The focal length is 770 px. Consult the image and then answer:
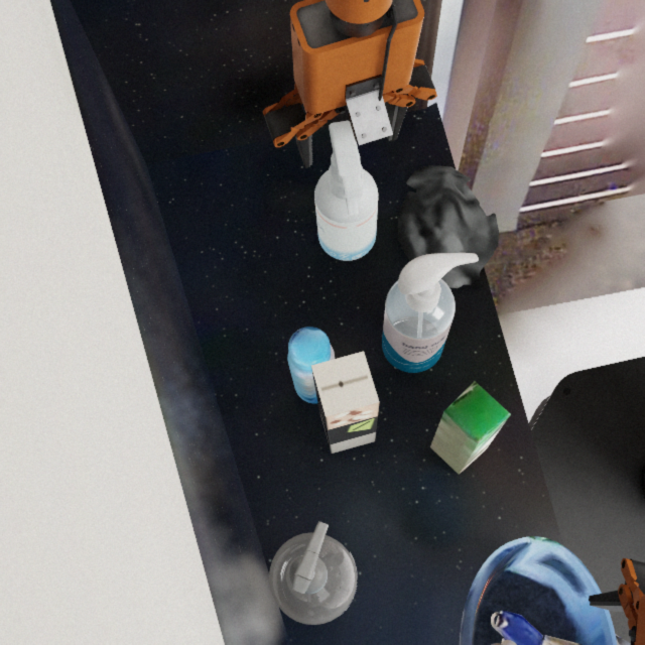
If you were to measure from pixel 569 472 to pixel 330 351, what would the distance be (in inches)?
28.74

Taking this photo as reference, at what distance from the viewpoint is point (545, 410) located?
4.311ft

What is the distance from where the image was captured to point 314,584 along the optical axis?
24.86 inches

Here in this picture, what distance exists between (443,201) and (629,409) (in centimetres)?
65.7

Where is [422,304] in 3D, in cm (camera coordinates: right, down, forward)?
(8.9, -1.6, 68.4)

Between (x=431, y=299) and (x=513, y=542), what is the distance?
0.714 feet

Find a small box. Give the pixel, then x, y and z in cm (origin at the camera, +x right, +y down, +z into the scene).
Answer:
(352, 392), at (2.5, 5.9, 65.1)

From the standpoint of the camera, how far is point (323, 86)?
0.541 m

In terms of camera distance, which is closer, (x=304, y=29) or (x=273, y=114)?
(x=304, y=29)

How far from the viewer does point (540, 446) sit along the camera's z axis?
129.3cm

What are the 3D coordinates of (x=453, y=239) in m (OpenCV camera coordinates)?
(0.144, -0.091, 0.852)

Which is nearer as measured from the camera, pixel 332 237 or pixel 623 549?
pixel 332 237

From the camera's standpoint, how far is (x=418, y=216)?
88.1 centimetres

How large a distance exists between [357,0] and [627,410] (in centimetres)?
104.0

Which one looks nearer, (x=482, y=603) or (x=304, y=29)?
(x=304, y=29)

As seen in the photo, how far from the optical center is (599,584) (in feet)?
3.983

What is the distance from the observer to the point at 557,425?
1304mm

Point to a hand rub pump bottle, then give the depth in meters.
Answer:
(424, 340), 0.719 meters

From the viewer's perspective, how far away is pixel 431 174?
88.7cm
